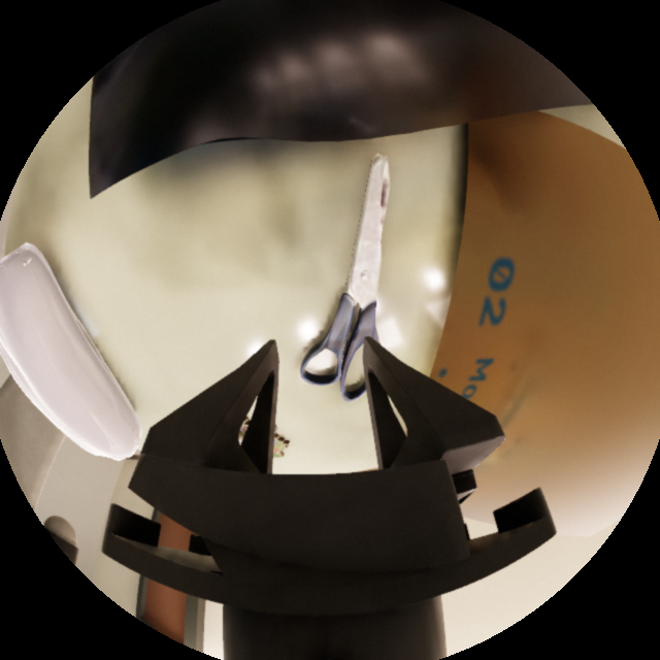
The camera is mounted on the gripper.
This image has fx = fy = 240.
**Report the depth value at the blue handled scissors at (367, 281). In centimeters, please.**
13.8 cm.

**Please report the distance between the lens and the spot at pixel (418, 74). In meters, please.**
It's about 0.044 m away.

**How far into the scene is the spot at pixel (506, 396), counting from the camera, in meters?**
It's roughly 0.133 m from the lens.

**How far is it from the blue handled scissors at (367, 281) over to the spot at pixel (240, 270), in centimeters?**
Roughly 7.8 cm.

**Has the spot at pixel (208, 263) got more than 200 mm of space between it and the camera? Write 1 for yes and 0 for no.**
0

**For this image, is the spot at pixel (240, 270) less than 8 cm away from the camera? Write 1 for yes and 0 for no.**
0

